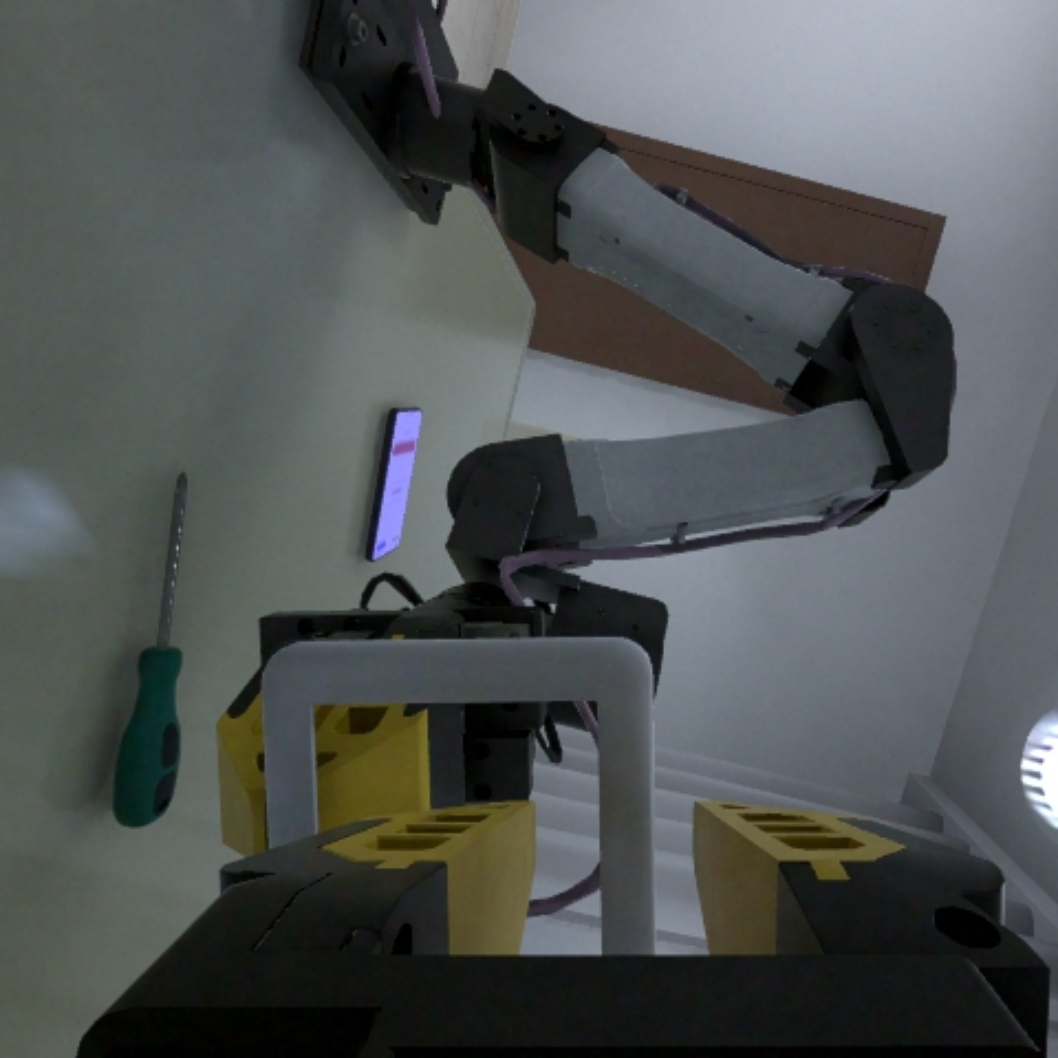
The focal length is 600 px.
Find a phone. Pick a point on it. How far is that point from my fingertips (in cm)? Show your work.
Where the fingertips would meet: at (614, 830), depth ≈ 12.9 cm
Phone: at (395, 428), depth ≈ 57.8 cm
Ahead = object depth - fingertip depth = 57.8 - 12.9 = 44.9 cm
Right of the fingertips ≈ -21.3 cm
Down from the fingertips ≈ -16.2 cm
Straight-line distance = √(ahead² + right² + down²) = √(44.9² + (-21.3)² + (-16.2)²) = 52.3 cm
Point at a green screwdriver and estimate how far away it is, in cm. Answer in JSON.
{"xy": [144, 743], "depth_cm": 32.3}
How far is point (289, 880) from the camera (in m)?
0.062
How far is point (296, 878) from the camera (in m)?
0.062
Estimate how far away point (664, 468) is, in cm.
32.7
